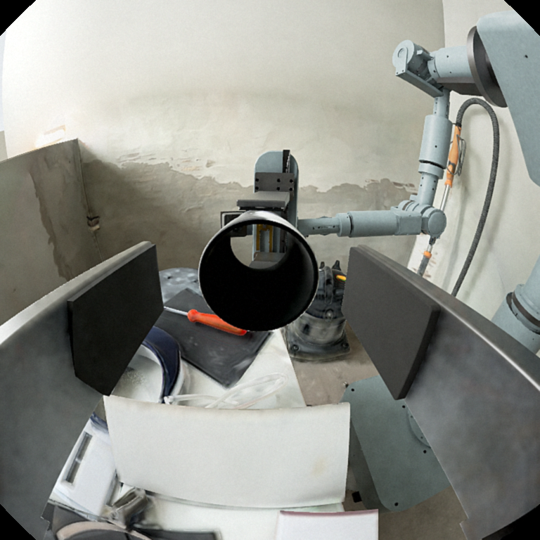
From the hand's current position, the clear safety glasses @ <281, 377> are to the right.
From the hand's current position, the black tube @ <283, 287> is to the right.
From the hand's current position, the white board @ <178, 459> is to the left.
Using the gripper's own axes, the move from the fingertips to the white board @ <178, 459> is 3.5 inches left, 8.6 inches down and 1.3 inches forward.
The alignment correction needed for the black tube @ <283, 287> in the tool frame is 0.6 inches right and 0.8 inches down.
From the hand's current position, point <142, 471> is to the left.
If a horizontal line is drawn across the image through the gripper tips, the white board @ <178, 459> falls below it.
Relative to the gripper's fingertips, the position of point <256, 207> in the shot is higher.
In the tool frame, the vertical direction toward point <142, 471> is down.
